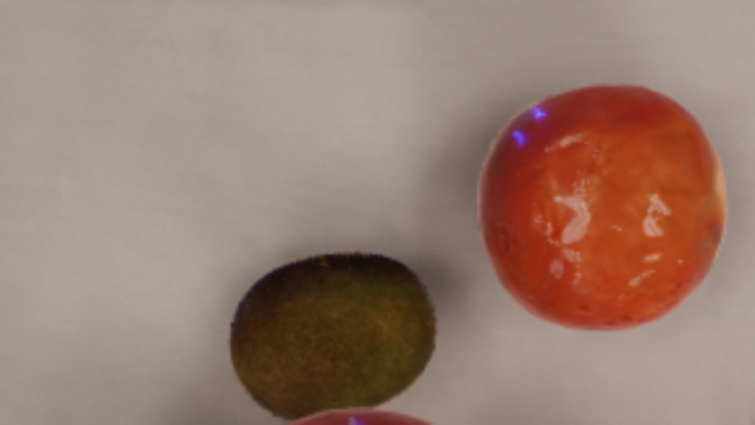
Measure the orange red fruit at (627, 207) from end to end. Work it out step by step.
Physical span ≈ 7.2 cm
Edges: (475, 207), (726, 207)
Span in the image = 726 - 475 = 251 px
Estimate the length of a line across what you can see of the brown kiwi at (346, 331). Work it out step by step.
Physical span ≈ 6.9 cm
Edges: (230, 350), (434, 317)
Span in the image = √((434 - 230)² + (350 - 317)²) = 207 px
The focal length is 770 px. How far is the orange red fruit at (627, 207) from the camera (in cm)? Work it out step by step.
Depth = focal length · physical span / span in the image = 770 · 7.2 / 251 = 22.1 cm
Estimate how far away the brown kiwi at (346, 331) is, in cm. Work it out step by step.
Depth = focal length · physical span / span in the image = 770 · 6.9 / 207 = 25.7 cm
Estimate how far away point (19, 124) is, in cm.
27.2
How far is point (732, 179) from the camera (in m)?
0.280
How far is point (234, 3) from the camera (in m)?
0.256
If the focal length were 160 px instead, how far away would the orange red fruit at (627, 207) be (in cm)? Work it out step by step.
Depth = focal length · physical span / span in the image = 160 · 7.2 / 251 = 4.6 cm
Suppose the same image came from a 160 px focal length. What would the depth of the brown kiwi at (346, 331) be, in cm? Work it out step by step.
Depth = focal length · physical span / span in the image = 160 · 6.9 / 207 = 5.3 cm
